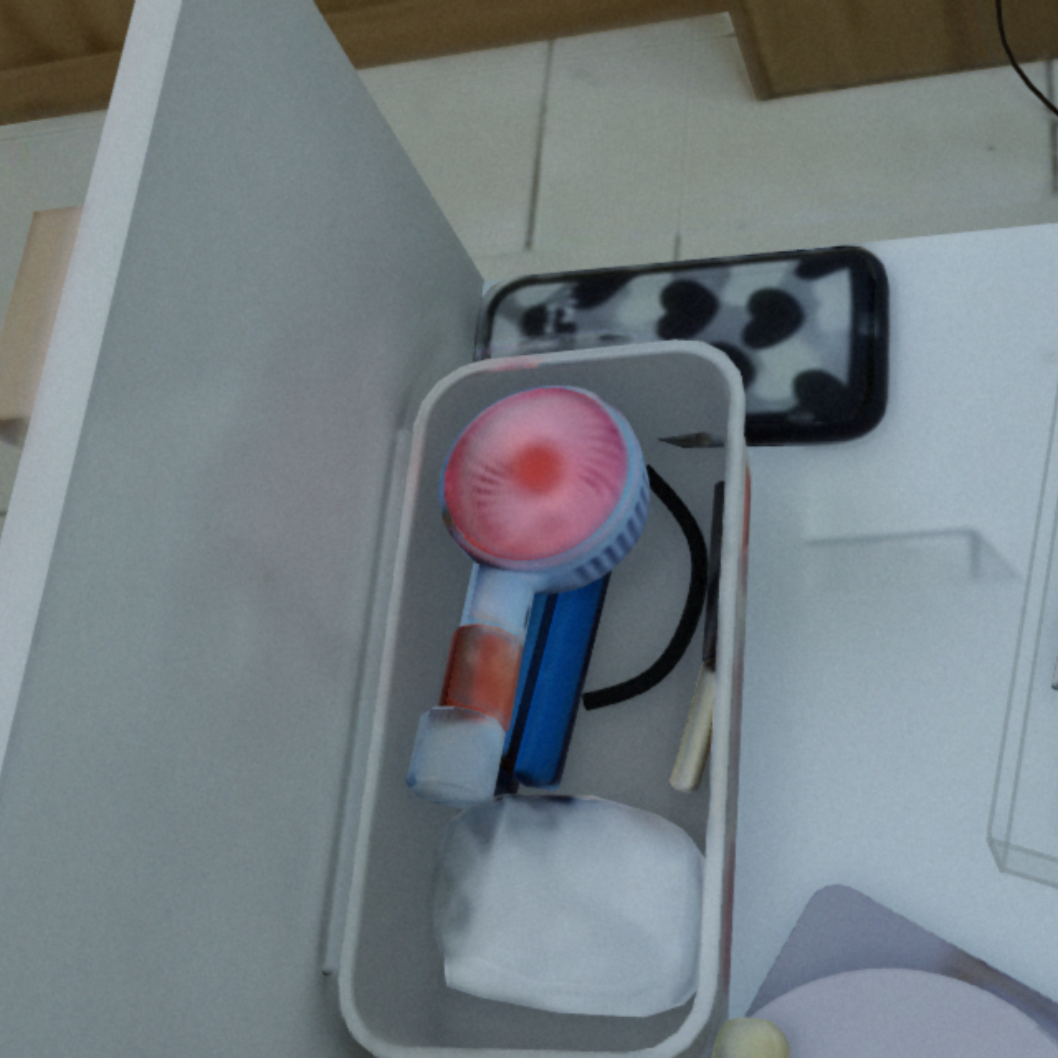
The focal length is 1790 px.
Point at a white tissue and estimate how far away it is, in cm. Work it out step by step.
Location: (579, 863)
Edges: (561, 1013), (572, 795)
Size in pixels = sqrt((572 - 561)^2 + (1013 - 795)^2) = 218 px
Physical size ≈ 6.6 cm
Distance = focal length * physical size / size in pixels = 1790 * 6.6 / 218 = 54.2 cm
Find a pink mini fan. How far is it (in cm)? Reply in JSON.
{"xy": [519, 480], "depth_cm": 59.0}
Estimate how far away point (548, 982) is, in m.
0.529
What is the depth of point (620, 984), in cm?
52.4
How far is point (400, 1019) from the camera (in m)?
0.549
